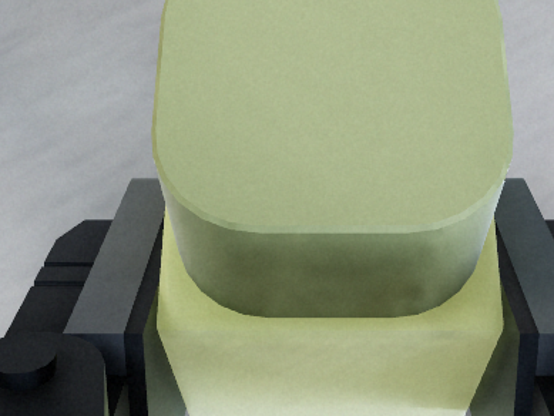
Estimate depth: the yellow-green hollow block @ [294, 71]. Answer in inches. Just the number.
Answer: 3.4
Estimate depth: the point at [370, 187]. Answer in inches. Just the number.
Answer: 3.2
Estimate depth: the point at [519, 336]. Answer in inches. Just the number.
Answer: 3.5
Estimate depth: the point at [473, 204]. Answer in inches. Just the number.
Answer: 3.2
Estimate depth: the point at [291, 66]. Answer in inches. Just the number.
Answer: 3.4
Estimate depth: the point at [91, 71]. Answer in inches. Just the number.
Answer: 6.6
